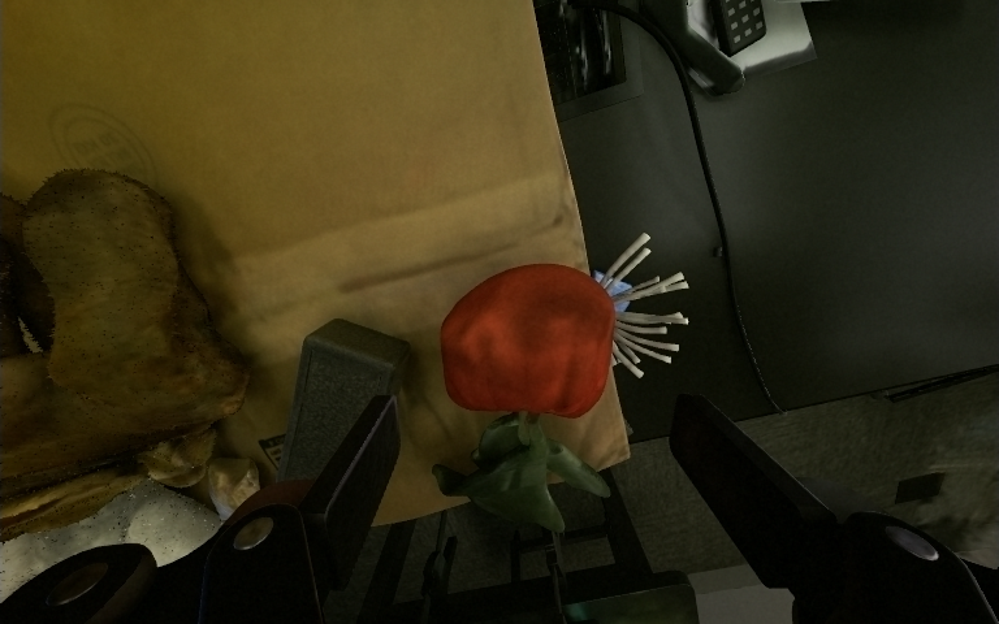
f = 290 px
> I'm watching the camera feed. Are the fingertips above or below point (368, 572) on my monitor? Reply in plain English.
The fingertips appear above point (368, 572) in the camera image.
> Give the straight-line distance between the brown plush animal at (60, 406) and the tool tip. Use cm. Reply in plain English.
It's 20.3 centimeters.
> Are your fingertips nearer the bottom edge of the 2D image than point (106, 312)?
Yes.
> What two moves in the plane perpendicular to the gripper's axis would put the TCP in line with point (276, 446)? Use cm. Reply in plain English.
Go 16.7 centimeters left and 9.4 centimeters down.
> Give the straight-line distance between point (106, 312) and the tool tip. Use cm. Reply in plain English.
It's 17.2 centimeters.
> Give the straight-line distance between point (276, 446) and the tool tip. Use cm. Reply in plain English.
It's 20.6 centimeters.
